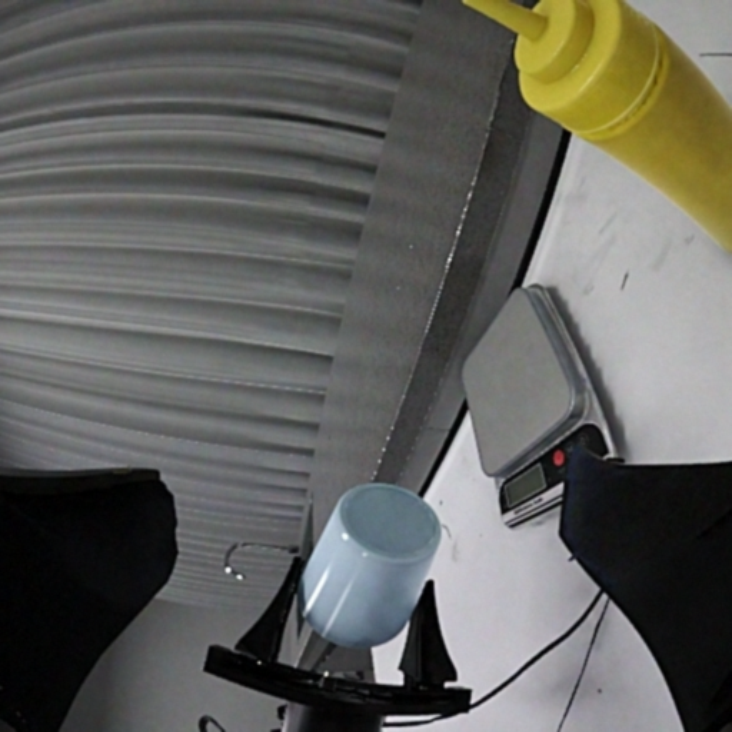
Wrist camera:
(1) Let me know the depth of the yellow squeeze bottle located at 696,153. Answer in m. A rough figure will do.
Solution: 0.08 metres
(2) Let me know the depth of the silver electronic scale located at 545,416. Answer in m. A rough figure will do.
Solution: 0.26 metres
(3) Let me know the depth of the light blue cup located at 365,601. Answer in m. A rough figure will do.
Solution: 0.15 metres
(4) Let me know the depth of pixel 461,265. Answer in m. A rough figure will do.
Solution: 0.34 metres
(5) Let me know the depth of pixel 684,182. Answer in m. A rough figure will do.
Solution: 0.09 metres
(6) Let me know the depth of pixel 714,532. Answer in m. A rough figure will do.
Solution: 0.03 metres
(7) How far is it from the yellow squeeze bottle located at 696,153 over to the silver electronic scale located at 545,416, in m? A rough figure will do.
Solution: 0.22 metres
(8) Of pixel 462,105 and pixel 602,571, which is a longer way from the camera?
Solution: Pixel 462,105
